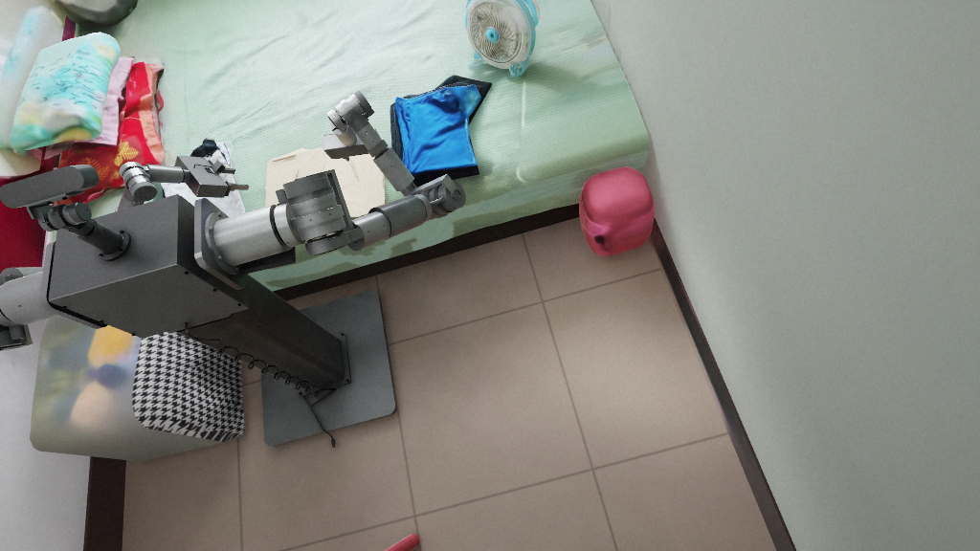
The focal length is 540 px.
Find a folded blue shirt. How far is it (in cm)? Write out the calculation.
Position in the image: (423, 137)
Endpoints: (397, 134), (468, 127)
Size in pixels = √((468 - 397)² + (134 - 127)²) = 71 px
Actual size ≈ 23.2 cm
Distance from the camera = focal length · actual size / size in pixels = 540 · 23.2 / 71 = 176.5 cm
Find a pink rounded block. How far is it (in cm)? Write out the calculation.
Position in the image: (606, 201)
Endpoints: (580, 221), (653, 200)
Size in pixels = √((653 - 580)² + (221 - 200)²) = 76 px
Actual size ≈ 24.8 cm
Distance from the camera = focal length · actual size / size in pixels = 540 · 24.8 / 76 = 176.2 cm
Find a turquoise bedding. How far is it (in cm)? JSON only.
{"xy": [63, 113], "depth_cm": 172.8}
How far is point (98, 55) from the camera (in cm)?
188.3
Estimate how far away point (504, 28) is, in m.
1.712
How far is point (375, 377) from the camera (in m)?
1.943
